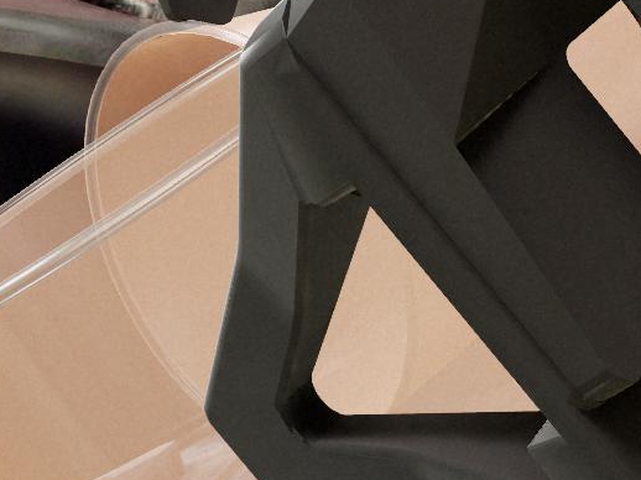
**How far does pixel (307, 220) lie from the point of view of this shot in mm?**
335

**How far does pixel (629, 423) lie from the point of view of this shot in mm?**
318

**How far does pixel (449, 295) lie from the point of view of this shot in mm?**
318

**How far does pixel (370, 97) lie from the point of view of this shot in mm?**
311

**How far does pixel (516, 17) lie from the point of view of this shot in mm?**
316

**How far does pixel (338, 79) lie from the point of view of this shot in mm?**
312

